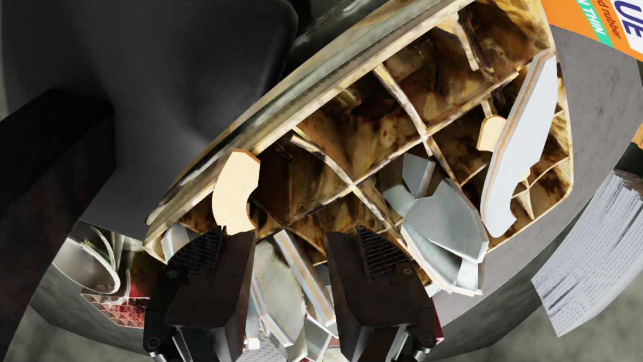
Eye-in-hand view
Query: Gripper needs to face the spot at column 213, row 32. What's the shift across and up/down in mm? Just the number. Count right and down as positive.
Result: [-100, -163]
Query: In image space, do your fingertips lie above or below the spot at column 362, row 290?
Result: Above
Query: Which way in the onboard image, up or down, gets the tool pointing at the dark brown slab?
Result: up
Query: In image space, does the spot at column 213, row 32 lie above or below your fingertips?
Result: Above
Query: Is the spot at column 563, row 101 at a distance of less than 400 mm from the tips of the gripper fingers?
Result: Yes
